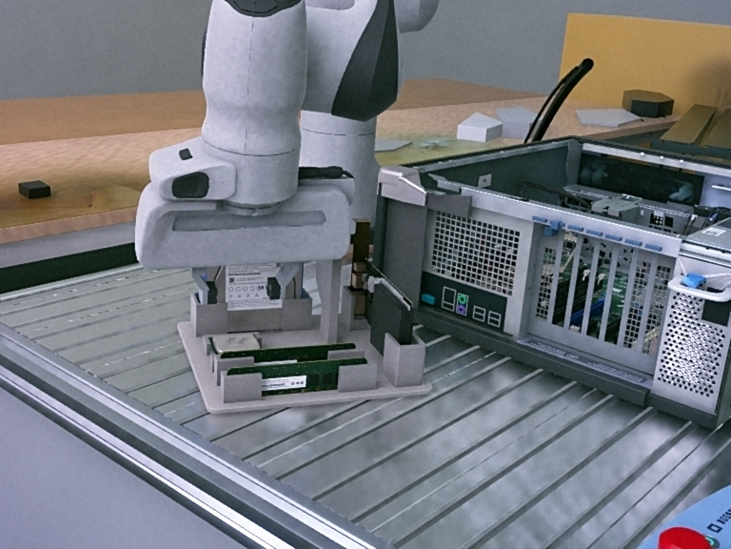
Input: Could you tell me how far apart the surface at column 306, row 150 and the ram stick seen at column 276, row 382 really are? No need to be exact. Answer in a sentence.
Output: I'd say 0.53 meters.
Input: How much distance lies between the surface at column 497, row 311 and the surface at column 582, row 404, point to point? No need to be exact. Answer in a sentence.
Output: They're about 0.15 meters apart.
Input: What's the depth of the ram stick seen at column 276, row 382 in this frame? No need to be exact. Tell me briefly.
Output: Approximately 0.81 meters.
Input: Judging from the image, how far is the surface at column 600, row 265 from the surface at column 67, row 473? No need to be exact. Tell me briefly.
Output: Just about 0.72 meters.
Input: In this image, which is closer: the surface at column 306, row 150 or the surface at column 50, row 405? Answer in a sentence.
Output: It looks like the surface at column 50, row 405 is nearer.
Input: Between the surface at column 497, row 311 and the surface at column 600, row 265, which is nearer the lens? Tell me briefly.
Output: the surface at column 497, row 311
Input: What distance separates the surface at column 310, row 151 from the camera? No need to be exact. Tell me briefly.
Output: Close to 1.25 meters.
